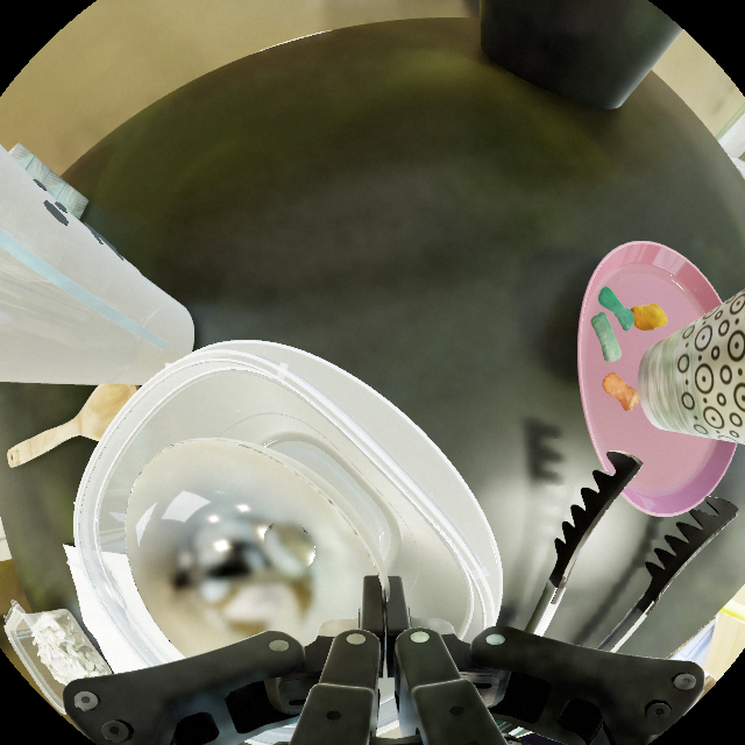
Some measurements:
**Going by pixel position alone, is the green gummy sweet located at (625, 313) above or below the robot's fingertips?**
above

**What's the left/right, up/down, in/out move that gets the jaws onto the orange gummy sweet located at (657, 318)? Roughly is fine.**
right by 7 in, up by 5 in and forward by 1 in

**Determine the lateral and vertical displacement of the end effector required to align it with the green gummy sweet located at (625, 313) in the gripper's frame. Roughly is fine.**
right by 6 in and up by 5 in

